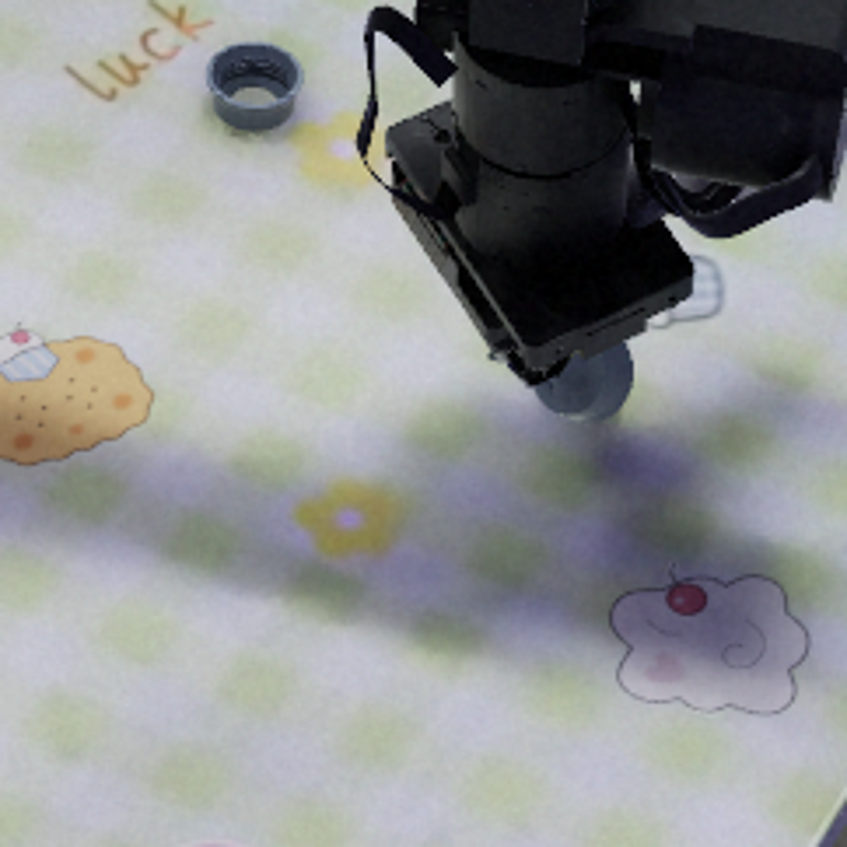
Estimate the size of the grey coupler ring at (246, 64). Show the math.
Physical size ≈ 3.3 cm
Edge pixels: (210, 87), (301, 87)
Size in the image = 301 − 210 = 91 px
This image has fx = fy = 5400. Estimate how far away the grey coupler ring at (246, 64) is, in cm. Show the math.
Depth = focal length × physical size / size in the image = 5400 × 3.3 / 91 = 195.8 cm
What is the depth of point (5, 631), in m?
1.819
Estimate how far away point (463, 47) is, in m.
1.679
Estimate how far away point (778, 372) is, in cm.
194.0
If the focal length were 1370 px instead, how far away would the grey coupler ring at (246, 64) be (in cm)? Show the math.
Depth = focal length × physical size / size in the image = 1370 × 3.3 / 91 = 49.7 cm
